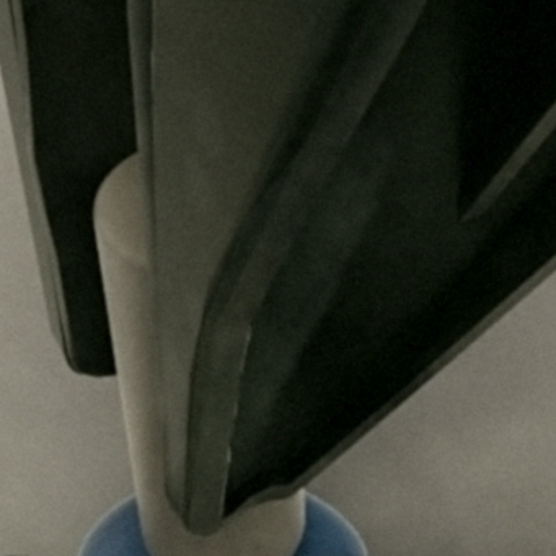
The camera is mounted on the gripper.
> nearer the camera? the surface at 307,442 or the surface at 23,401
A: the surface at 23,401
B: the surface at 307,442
B
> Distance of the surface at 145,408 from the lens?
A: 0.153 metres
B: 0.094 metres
B
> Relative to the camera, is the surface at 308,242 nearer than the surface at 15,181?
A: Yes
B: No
A
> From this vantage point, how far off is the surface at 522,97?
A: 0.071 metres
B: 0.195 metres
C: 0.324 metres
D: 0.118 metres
A
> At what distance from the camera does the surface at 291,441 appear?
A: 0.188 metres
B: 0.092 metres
B
